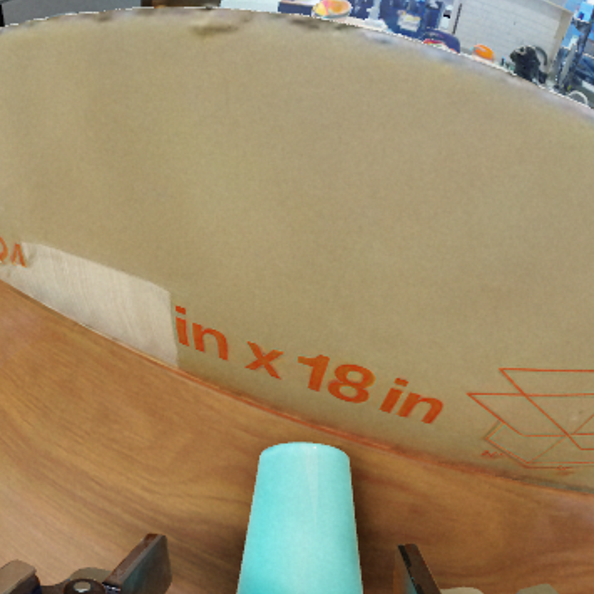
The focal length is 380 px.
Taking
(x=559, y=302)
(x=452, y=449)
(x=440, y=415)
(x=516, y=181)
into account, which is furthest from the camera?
(x=452, y=449)

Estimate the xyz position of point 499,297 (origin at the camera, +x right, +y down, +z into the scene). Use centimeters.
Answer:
(8.3, 0.0, 14.2)

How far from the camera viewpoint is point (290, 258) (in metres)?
0.162

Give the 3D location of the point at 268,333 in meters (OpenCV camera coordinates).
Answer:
(-0.015, 0.019, 0.194)

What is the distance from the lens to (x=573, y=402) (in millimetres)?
162

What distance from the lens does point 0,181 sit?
19.0 cm

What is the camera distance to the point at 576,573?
0.130 metres

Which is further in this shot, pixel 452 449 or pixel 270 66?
pixel 452 449

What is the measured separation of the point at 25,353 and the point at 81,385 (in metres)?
0.048

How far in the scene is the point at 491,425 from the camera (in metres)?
0.189

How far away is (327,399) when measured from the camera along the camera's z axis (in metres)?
0.216

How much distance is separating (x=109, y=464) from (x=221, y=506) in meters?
0.059

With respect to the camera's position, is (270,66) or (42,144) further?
(42,144)

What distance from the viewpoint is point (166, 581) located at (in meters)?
0.102

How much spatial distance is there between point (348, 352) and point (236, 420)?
0.066 m

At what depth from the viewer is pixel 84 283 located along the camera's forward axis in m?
0.218

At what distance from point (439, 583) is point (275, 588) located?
90 millimetres
